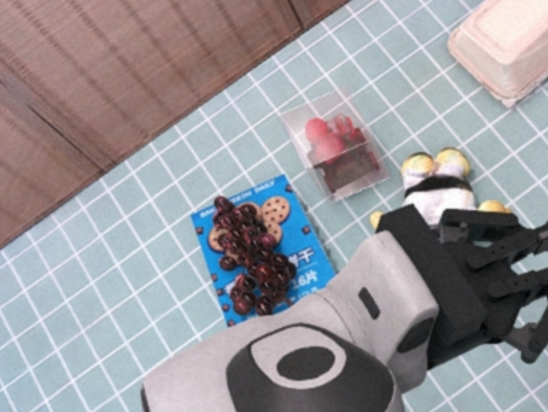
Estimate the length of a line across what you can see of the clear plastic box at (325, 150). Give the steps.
Physical size ≈ 8.3 cm
Edge pixels: (301, 162), (368, 129)
Size in the image = √((368 - 301)² + (162 - 129)²) = 75 px
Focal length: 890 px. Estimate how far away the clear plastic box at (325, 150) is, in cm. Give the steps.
Depth = focal length · physical size / size in the image = 890 · 8.3 / 75 = 98.5 cm
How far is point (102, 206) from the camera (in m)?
1.14
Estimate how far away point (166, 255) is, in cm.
110.2
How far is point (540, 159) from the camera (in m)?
1.05
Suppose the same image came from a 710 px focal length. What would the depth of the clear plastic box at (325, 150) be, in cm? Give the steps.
Depth = focal length · physical size / size in the image = 710 · 8.3 / 75 = 78.6 cm
